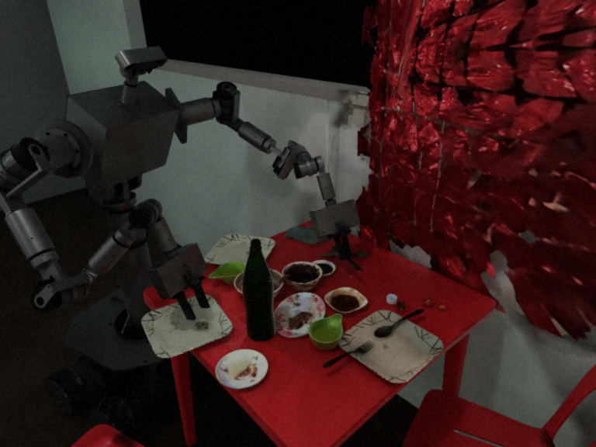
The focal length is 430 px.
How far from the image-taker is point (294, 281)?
1362mm

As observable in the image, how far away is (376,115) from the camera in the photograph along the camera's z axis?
140.7 centimetres

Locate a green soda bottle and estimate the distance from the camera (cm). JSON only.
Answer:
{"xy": [258, 312], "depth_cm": 109.0}

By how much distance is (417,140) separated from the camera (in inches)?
50.91

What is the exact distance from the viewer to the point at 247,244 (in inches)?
62.50

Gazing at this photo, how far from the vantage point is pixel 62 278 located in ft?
3.436

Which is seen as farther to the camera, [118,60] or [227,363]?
[118,60]

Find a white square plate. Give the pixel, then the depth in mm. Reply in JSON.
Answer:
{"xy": [392, 354], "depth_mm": 1085}

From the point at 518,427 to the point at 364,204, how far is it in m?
0.833

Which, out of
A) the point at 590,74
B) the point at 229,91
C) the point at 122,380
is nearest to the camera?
the point at 590,74

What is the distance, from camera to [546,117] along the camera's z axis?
102.9 centimetres

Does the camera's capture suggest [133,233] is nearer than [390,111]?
Yes

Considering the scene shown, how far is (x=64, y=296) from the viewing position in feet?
3.342

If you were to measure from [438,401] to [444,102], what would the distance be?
0.882 m

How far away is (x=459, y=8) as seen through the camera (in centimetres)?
108.6

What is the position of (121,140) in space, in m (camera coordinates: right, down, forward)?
(-0.529, -0.250, 1.298)

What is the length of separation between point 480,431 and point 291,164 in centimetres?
102.9

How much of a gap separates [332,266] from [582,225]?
710 millimetres

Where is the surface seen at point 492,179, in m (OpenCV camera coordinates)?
(0.527, -0.119, 1.175)
